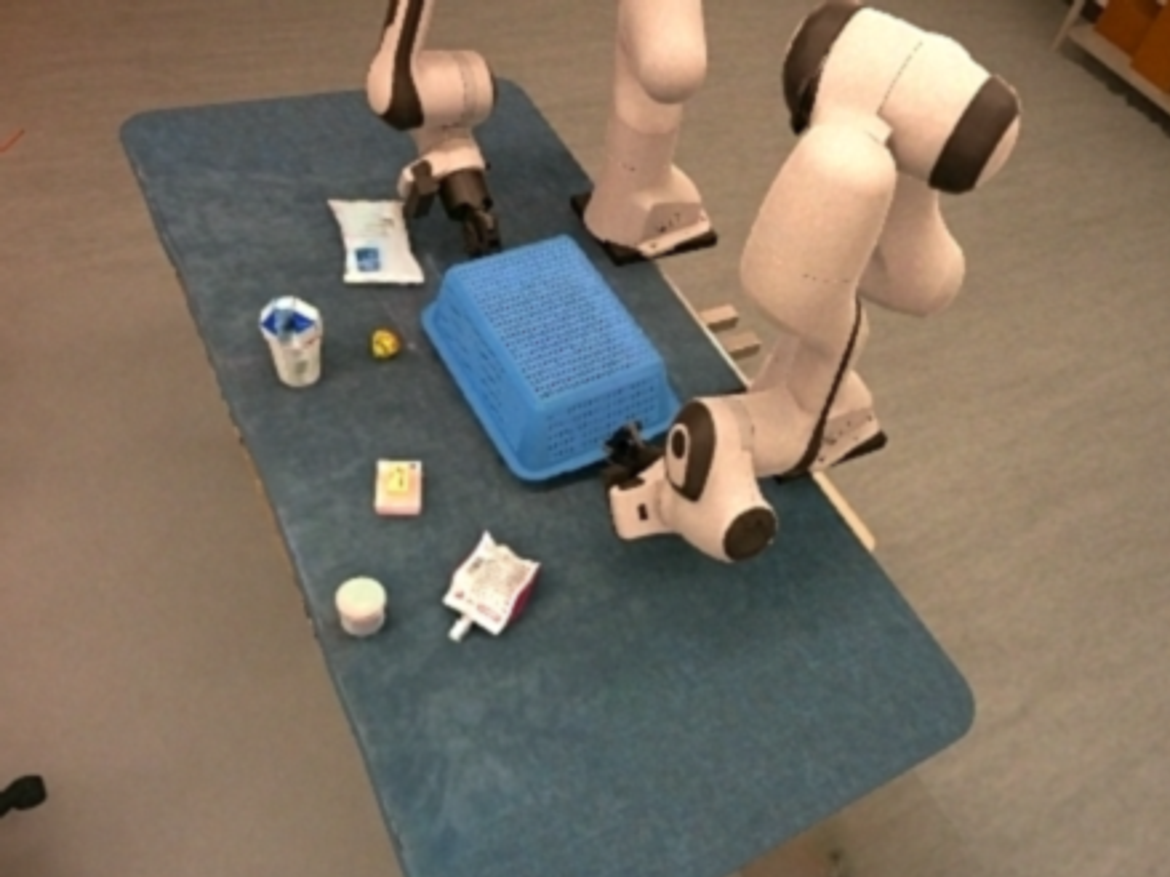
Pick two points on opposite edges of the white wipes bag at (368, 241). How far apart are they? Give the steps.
Actual size ≈ 9.5 cm
Edges: (347, 246), (407, 234)
Size in the image = sqrt((407 - 347)^2 + (246 - 234)^2) = 61 px
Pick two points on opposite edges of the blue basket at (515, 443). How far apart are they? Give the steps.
Actual size ≈ 25.1 cm
Edges: (469, 402), (624, 309)
Size in the image = sqrt((624 - 469)^2 + (402 - 309)^2) = 181 px
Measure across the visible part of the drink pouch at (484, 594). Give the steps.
Actual size ≈ 10.1 cm
Edges: (468, 623), (510, 552)
Size in the image = sqrt((510 - 468)^2 + (623 - 552)^2) = 82 px
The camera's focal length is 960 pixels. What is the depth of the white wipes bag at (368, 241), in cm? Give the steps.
Distance from the camera = focal length * actual size / size in the image = 960 * 9.5 / 61 = 149.5 cm
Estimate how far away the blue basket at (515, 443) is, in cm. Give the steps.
Distance from the camera = focal length * actual size / size in the image = 960 * 25.1 / 181 = 133.1 cm
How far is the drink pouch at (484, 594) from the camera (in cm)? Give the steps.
Distance from the camera = focal length * actual size / size in the image = 960 * 10.1 / 82 = 118.2 cm
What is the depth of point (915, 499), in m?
2.472
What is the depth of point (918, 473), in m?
2.532
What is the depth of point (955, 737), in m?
1.203
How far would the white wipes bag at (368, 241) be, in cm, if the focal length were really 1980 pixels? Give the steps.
Distance from the camera = focal length * actual size / size in the image = 1980 * 9.5 / 61 = 308.4 cm
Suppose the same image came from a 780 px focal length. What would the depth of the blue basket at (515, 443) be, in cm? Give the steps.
Distance from the camera = focal length * actual size / size in the image = 780 * 25.1 / 181 = 108.2 cm
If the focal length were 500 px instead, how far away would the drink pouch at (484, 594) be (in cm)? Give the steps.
Distance from the camera = focal length * actual size / size in the image = 500 * 10.1 / 82 = 61.6 cm
